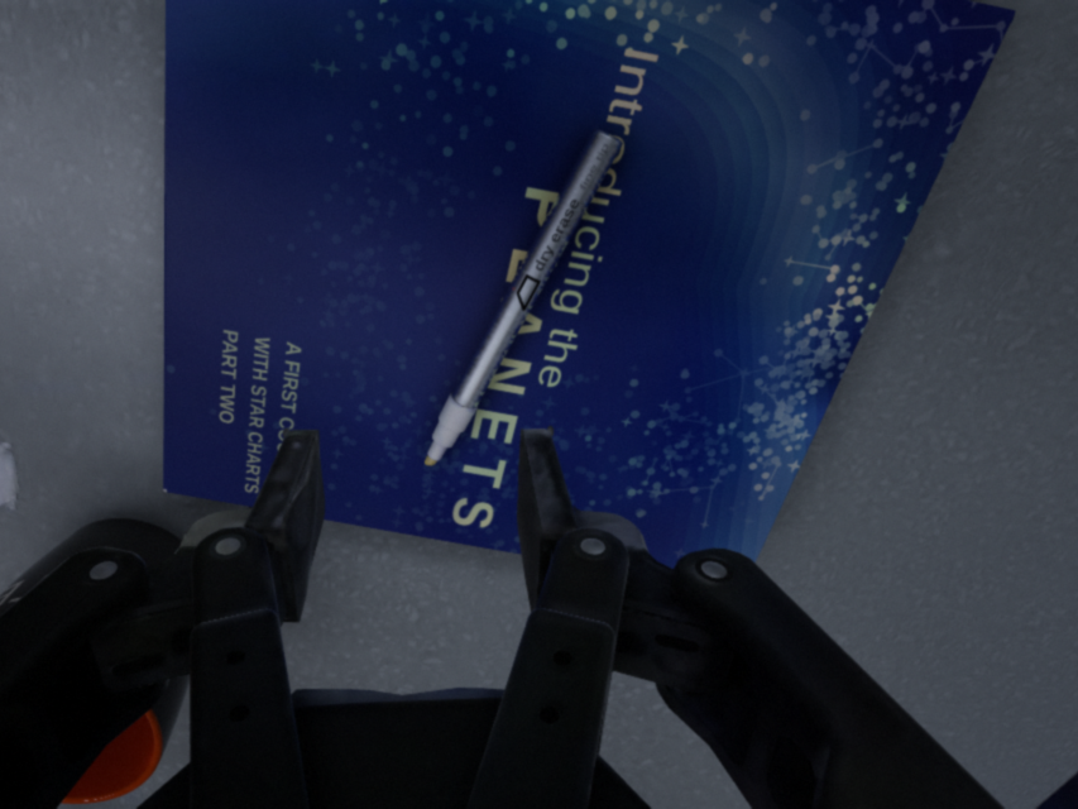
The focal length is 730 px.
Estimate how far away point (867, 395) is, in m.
0.294
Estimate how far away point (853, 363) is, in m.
0.288
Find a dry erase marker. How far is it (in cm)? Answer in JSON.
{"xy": [575, 207], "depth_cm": 22.0}
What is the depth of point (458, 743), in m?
0.090
